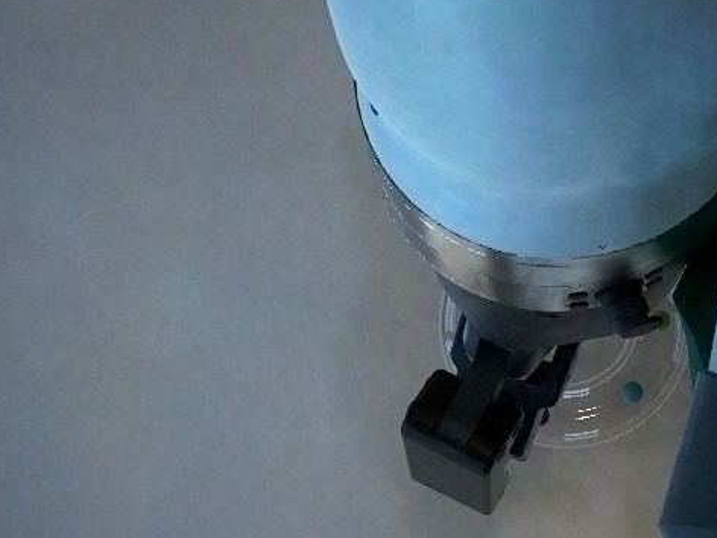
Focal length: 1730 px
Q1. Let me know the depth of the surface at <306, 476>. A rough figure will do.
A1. approximately 59 cm

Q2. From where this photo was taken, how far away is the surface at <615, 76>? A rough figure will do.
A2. approximately 27 cm

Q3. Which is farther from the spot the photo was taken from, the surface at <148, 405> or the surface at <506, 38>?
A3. the surface at <148, 405>

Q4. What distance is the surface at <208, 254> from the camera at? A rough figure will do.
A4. approximately 62 cm

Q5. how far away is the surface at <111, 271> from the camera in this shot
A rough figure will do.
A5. approximately 62 cm

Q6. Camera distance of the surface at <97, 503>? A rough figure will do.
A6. approximately 60 cm

